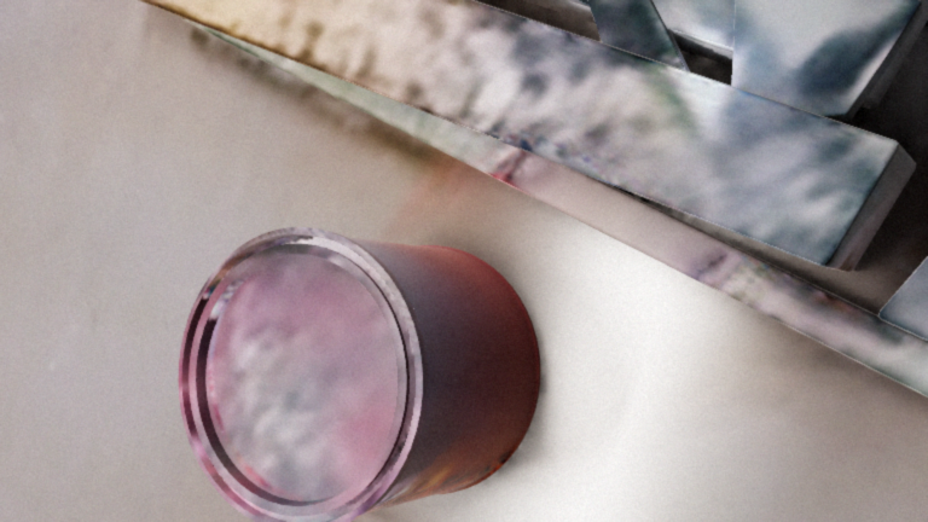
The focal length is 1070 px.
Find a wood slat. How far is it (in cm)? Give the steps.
Location: (493, 67)
Edge pixels: (507, 143), (546, 24)
Size in pixels = √((546 - 507)² + (143 - 24)²) = 125 px
True size ≈ 3.9 cm
Depth = focal length × true size / size in pixels = 1070 × 3.9 / 125 = 33.4 cm
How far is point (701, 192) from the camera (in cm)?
30.5
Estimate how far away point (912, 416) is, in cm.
31.7
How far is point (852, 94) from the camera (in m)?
0.289
